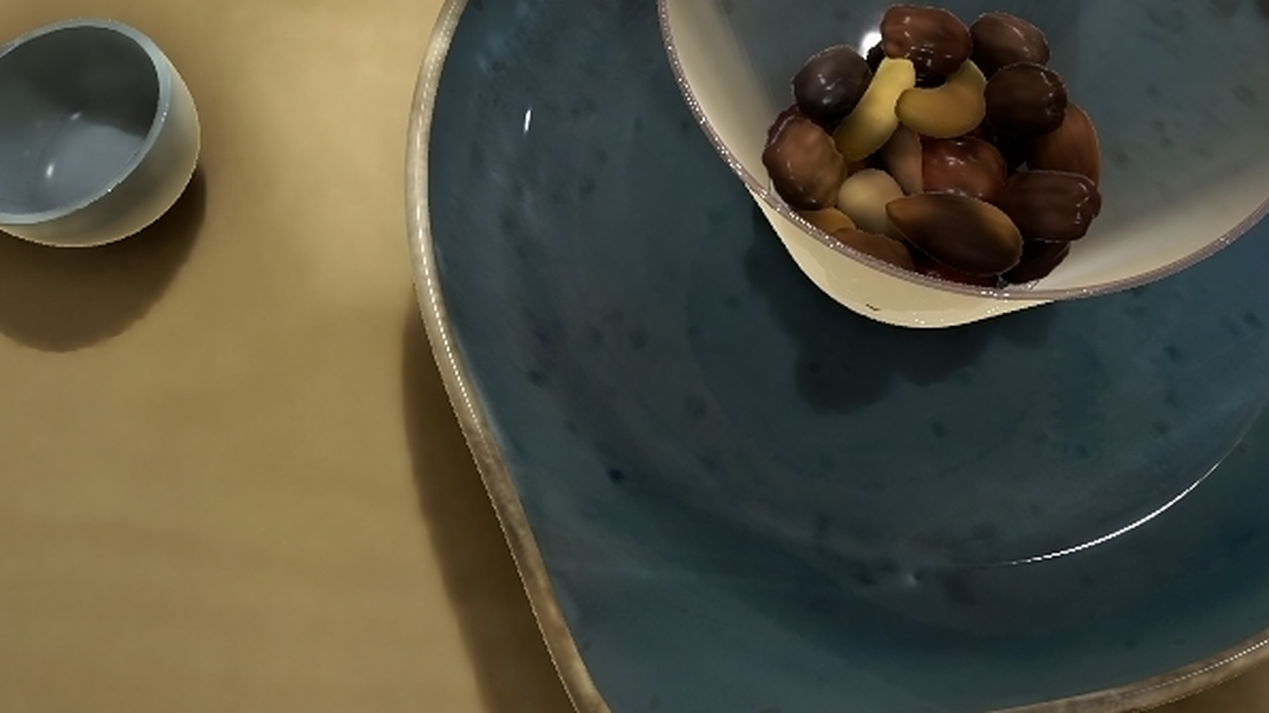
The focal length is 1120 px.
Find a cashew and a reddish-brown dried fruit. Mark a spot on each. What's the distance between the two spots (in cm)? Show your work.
Cashew: pixel (878, 111), depth ≈ 19.1 cm
Reddish-brown dried fruit: pixel (805, 147), depth ≈ 18.9 cm
Gap in the image plane ≈ 1.4 cm
Depth gap = 19.1 - 18.9 = 0.2 cm
Straight-line distance = sqrt(gap in the image plane^2 + depth gap^2) = sqrt(1.4^2 + 0.2^2) = 1.4 cm
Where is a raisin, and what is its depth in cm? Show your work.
Position in the image: (848, 77)
Edges: (807, 62), (855, 105)
Size in the image = sqrt((855 - 807)^2 + (105 - 62)^2) = 64 px
True size ≈ 1.1 cm
Distance from the camera = focal length * true size / size in the image = 1120 * 1.1 / 64 = 19.2 cm
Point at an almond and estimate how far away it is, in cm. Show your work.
Position in the image: (963, 245)
Edges: (888, 203), (1019, 255)
Size in the image = sqrt((1019 - 888)^2 + (255 - 203)^2) = 141 px
True size ≈ 2.3 cm
Distance from the camera = focal length * true size / size in the image = 1120 * 2.3 / 141 = 18.3 cm
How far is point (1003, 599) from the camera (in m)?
0.181
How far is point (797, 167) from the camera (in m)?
0.186
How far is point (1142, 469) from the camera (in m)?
0.192
